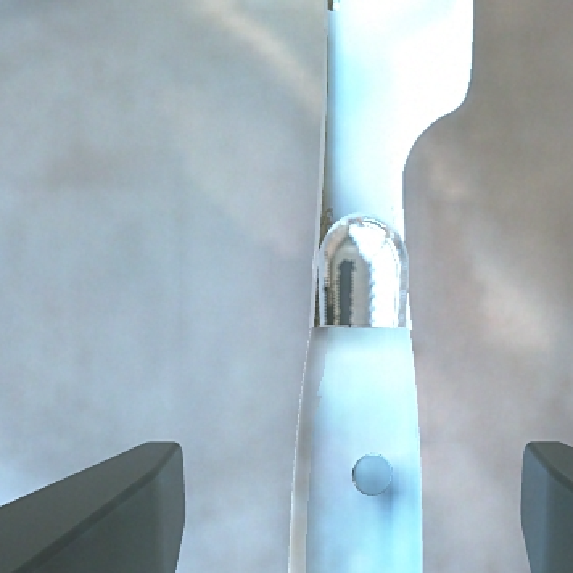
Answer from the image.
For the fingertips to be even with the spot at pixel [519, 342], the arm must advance 7.9 centimeters.
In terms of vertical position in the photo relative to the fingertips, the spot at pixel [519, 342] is further up.
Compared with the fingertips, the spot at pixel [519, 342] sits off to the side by 3.4 centimeters to the right.
